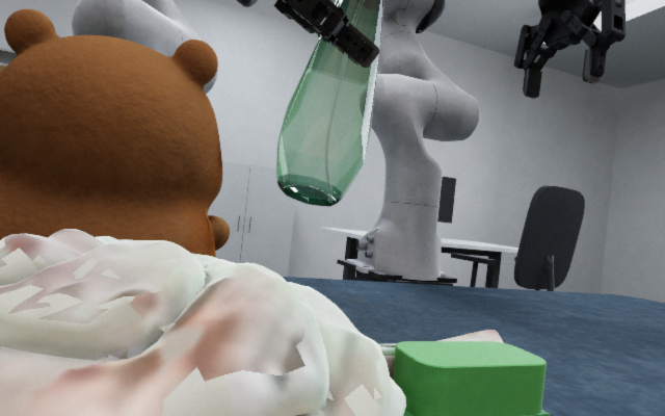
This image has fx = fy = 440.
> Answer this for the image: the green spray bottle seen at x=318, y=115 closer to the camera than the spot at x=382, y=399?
no
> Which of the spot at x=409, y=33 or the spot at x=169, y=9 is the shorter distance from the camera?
In the depth comparison of the spot at x=409, y=33 and the spot at x=169, y=9, the closer one is the spot at x=169, y=9.
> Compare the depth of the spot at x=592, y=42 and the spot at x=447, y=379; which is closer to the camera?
The spot at x=592, y=42 and the spot at x=447, y=379 differ in depth, and the closer of them is the spot at x=447, y=379.
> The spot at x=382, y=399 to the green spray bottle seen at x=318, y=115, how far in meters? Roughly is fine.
In the real scene, the spot at x=382, y=399 and the green spray bottle seen at x=318, y=115 are separated by 0.36 metres, point to point.
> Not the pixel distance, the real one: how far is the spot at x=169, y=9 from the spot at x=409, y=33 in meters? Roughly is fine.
The real-world distance between the spot at x=169, y=9 and the spot at x=409, y=33 is approximately 0.50 metres.
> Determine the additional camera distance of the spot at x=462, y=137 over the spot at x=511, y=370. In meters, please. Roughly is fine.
From the viewpoint, the spot at x=462, y=137 is farther than the spot at x=511, y=370 by approximately 0.73 metres.
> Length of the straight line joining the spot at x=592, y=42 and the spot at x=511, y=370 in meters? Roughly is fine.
The spot at x=511, y=370 lies at a distance from the spot at x=592, y=42 of about 0.50 metres.
